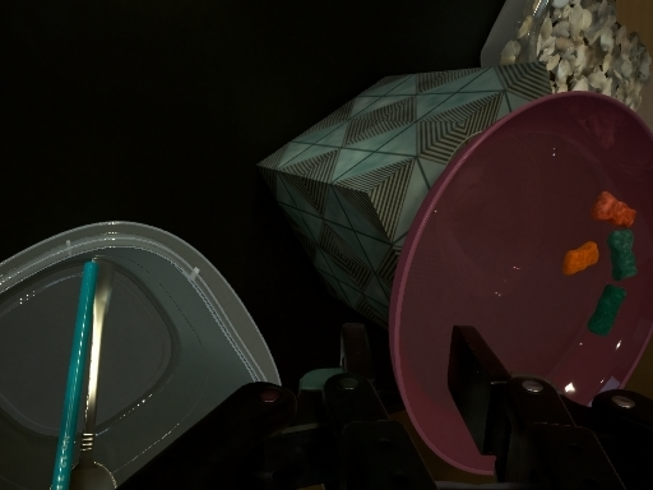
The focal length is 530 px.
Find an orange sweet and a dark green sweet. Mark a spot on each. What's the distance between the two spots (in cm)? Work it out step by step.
Orange sweet: pixel (580, 255), depth ≈ 27.7 cm
Dark green sweet: pixel (601, 322), depth ≈ 29.9 cm
Offset across the image ≈ 4.4 cm
Depth offset = 29.9 − 27.7 = 2.2 cm
Straight-line distance = √(offset across the image² + depth offset²) = √(4.4² + 2.2²) = 4.9 cm
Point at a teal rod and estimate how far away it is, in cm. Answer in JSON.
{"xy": [84, 328], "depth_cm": 27.1}
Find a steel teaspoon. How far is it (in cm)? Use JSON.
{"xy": [95, 475], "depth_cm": 26.6}
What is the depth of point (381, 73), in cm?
35.5
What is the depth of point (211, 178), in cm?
31.6
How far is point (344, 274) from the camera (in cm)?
31.4
